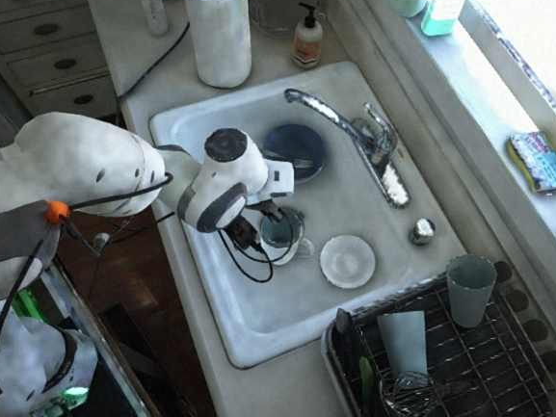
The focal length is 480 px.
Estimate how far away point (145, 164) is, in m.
0.57
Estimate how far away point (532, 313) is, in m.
0.94
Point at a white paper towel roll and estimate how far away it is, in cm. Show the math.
Position in the image: (218, 13)
Opposite edges: (190, 27), (248, 17)
Apparent size = sqrt((248 - 190)^2 + (27 - 17)^2) = 59 px
True size: about 12.9 cm
Distance from the camera = focal length * true size / apparent size = 480 * 12.9 / 59 = 104.9 cm
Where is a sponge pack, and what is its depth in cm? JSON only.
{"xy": [547, 169], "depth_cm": 84.8}
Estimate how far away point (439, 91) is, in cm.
101.6
